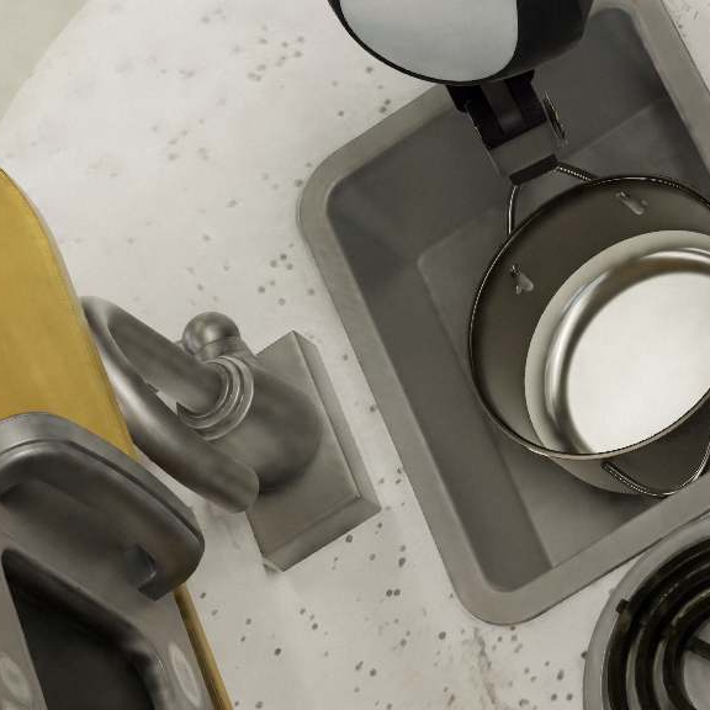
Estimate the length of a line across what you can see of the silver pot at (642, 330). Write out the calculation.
Actual size ≈ 13.1 cm
Edges: (580, 478), (680, 181)
Size in the image = sqrt((680 - 580)^2 + (478 - 181)^2) = 313 px
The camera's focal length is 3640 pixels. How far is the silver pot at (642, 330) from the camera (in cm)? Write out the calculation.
Depth = focal length * actual size / size in the image = 3640 * 13.1 / 313 = 152.3 cm
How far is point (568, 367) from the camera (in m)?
1.572
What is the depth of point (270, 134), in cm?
161.7
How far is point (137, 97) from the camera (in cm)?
166.3
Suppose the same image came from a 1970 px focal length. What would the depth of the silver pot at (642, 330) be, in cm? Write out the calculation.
Depth = focal length * actual size / size in the image = 1970 * 13.1 / 313 = 82.5 cm
